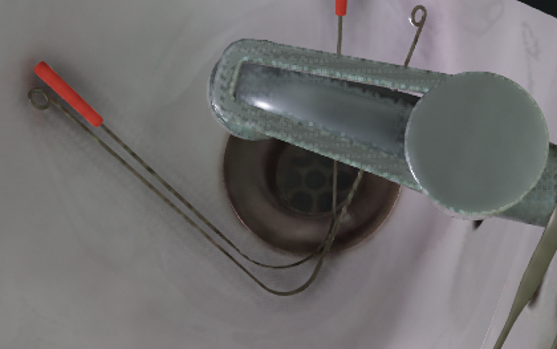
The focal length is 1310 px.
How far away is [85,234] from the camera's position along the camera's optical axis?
1.743 feet

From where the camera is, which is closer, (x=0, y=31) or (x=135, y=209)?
(x=0, y=31)

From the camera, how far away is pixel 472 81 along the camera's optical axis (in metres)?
0.216

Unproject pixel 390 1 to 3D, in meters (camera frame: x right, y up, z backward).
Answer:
(0.047, 0.072, -0.549)

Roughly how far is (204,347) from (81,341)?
51 millimetres

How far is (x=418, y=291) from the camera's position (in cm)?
49.7

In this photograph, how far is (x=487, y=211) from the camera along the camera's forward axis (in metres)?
0.214

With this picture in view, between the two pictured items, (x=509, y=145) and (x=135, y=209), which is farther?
(x=135, y=209)

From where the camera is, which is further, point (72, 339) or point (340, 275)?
point (340, 275)

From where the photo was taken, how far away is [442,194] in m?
0.216

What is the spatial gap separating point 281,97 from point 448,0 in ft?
0.907

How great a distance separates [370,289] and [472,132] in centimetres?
32.2

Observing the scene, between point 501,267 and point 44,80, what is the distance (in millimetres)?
205

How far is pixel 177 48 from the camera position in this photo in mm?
556

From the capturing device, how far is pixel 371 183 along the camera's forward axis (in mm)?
553

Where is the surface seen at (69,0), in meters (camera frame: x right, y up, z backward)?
(-0.081, 0.068, -0.520)

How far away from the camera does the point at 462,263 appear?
44.6 cm
